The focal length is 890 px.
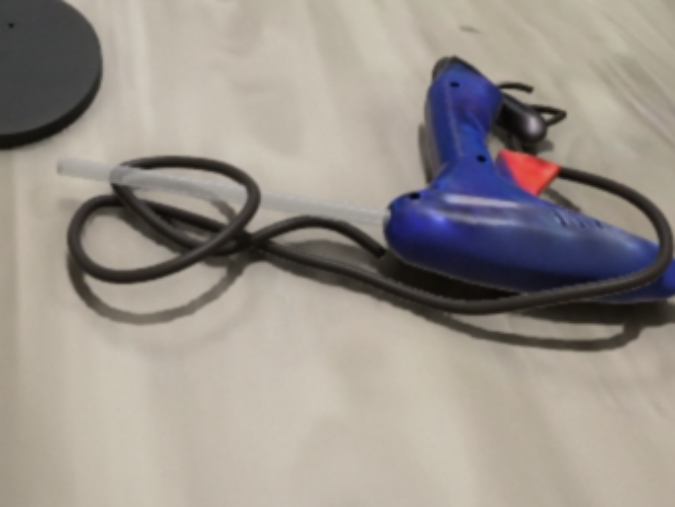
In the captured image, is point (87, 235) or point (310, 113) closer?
point (87, 235)

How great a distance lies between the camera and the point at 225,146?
37.8cm

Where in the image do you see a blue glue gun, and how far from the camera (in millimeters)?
[494,216], 318 millimeters

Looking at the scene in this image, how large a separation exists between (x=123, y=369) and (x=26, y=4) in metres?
0.223

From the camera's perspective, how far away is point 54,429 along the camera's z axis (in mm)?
274

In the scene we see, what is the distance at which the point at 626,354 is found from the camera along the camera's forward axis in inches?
12.58

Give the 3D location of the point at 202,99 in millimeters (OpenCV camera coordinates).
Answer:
(-61, -69, 400)

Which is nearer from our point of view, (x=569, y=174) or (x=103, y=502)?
(x=103, y=502)

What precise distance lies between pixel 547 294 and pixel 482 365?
0.032 meters

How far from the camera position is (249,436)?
0.918 feet

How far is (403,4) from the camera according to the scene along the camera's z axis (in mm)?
472

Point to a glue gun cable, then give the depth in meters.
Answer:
(247, 212), 0.314 meters

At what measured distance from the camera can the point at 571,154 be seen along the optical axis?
0.396 metres

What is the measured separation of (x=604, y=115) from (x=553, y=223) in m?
0.122

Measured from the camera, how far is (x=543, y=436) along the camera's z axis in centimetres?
29.2

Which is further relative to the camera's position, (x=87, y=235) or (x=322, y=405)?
(x=87, y=235)

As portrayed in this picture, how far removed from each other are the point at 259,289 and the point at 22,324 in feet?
0.276

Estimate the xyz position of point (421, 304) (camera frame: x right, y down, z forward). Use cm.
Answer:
(3.0, 1.8, 32.0)

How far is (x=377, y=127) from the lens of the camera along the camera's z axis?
0.397m
